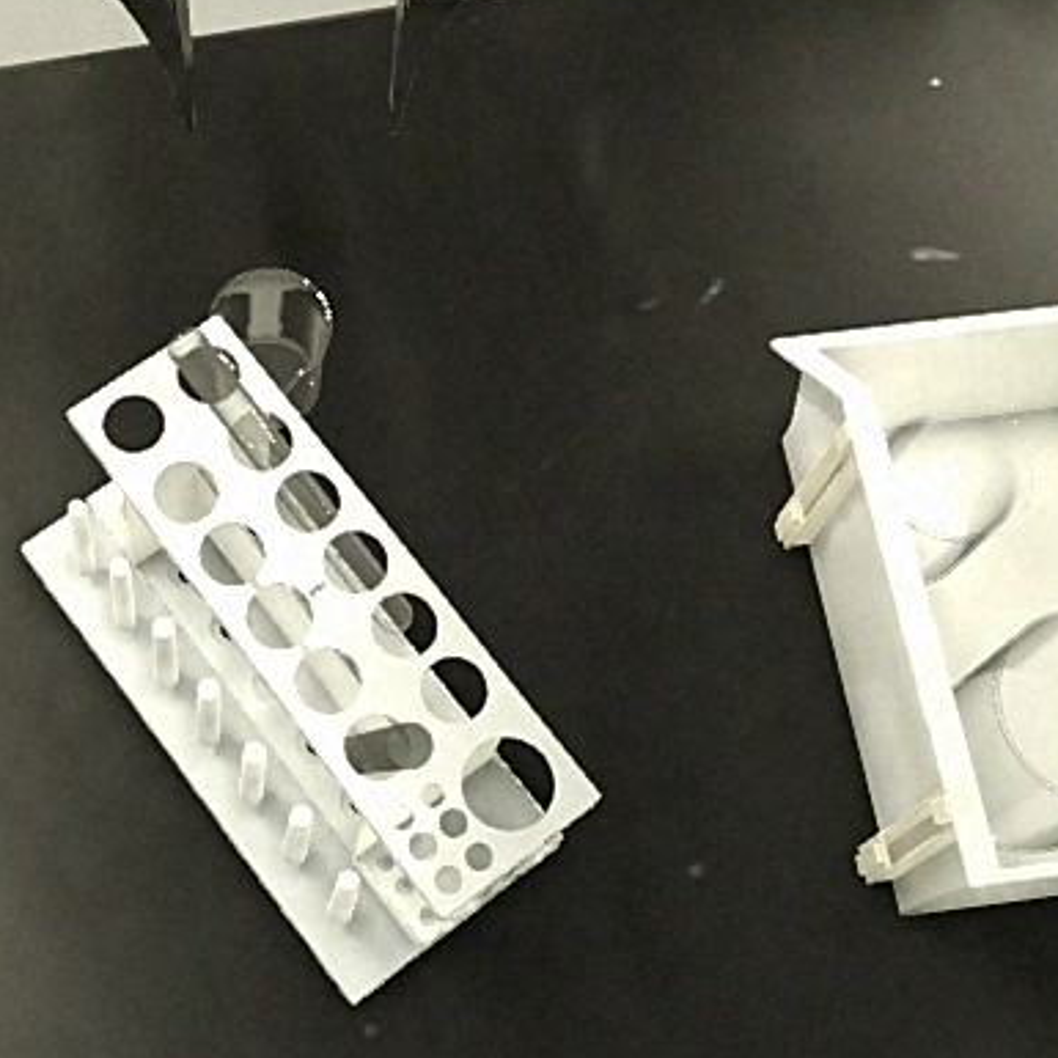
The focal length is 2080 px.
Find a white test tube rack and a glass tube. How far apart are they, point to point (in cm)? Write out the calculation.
White test tube rack: at (435, 812), depth ≈ 69.3 cm
Glass tube: at (270, 452), depth ≈ 73.8 cm
Gap in the image plane ≈ 13.1 cm
Depth gap = 73.8 - 69.3 = 4.5 cm
Total distance = √(gap in the image plane² + depth gap²) = √(13.1² + 4.5²) = 13.9 cm
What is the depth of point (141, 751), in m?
0.797
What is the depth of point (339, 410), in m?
0.853
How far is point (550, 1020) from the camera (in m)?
0.760
